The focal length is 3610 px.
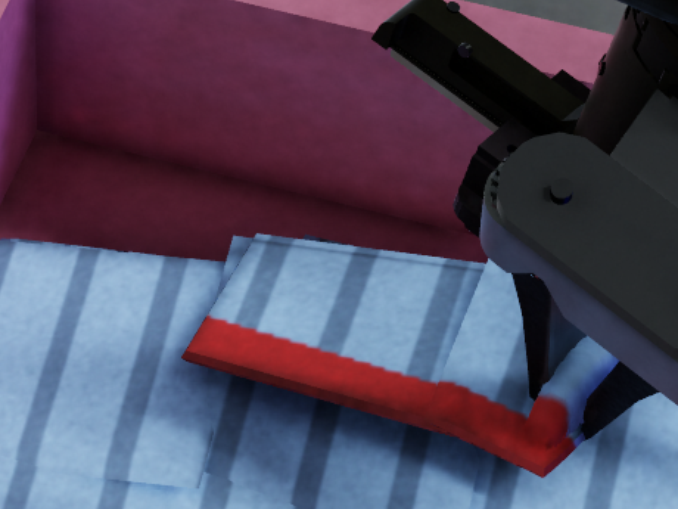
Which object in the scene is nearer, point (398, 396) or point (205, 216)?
point (398, 396)

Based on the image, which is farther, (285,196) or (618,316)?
(285,196)

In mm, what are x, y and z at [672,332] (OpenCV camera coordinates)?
(76, 18, 823)

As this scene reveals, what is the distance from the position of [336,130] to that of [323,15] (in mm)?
43

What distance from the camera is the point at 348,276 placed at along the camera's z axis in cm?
102.7

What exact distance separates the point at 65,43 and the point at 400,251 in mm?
118

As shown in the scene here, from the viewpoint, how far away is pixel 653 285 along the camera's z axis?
828 millimetres

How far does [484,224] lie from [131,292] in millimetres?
212

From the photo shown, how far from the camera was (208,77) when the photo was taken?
1.077 m

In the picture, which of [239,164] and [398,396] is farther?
[239,164]

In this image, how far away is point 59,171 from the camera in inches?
43.40

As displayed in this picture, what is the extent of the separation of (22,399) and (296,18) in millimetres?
138

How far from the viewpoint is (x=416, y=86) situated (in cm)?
105.5

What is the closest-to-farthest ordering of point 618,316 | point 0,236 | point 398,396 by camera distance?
1. point 618,316
2. point 398,396
3. point 0,236

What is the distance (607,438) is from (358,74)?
137mm

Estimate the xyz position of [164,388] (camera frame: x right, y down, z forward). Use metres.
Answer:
(-0.049, 0.038, 1.015)

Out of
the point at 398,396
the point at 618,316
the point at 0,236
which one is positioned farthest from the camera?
the point at 0,236

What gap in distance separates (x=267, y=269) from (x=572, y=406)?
0.110 meters

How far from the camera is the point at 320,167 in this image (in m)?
1.090

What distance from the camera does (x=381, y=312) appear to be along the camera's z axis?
1.015 metres

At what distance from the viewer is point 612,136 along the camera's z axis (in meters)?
0.881

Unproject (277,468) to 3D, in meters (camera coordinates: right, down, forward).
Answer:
(-0.017, 0.059, 0.997)

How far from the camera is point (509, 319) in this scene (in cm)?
100.4
